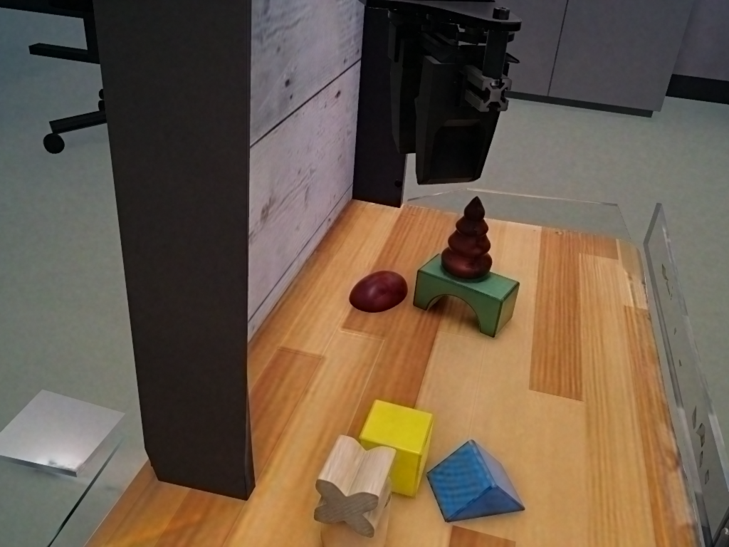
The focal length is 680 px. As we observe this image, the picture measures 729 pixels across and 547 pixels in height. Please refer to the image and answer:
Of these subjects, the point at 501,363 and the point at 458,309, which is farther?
the point at 458,309

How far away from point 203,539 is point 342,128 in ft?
1.088

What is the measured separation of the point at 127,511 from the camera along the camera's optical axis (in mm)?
298

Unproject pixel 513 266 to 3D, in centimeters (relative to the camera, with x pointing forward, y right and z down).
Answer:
(51.3, 11.3, -0.5)

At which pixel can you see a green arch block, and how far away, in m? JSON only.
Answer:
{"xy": [491, 315], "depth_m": 0.423}

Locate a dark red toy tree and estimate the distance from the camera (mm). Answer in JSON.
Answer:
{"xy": [469, 238], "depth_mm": 423}

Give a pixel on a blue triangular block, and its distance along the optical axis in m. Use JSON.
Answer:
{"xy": [458, 486], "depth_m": 0.310}

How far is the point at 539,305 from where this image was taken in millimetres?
468

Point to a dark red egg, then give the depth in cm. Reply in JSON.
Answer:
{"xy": [384, 297], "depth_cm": 44.6}

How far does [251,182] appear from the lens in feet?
1.196

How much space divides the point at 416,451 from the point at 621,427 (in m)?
0.134

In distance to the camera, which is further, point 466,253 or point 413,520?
point 466,253

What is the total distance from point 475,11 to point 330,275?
285 millimetres

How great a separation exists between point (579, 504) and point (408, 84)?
8.21 inches

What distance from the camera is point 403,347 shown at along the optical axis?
1.361ft

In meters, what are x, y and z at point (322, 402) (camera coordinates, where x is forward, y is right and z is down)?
(0.368, -0.023, 0.070)

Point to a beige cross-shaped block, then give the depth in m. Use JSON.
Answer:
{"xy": [353, 483], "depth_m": 0.256}

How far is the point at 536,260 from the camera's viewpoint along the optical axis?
20.63 inches

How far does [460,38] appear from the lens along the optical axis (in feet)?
0.748

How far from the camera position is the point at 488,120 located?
240 millimetres

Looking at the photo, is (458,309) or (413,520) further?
(458,309)

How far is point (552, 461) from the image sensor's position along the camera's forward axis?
34.2 cm
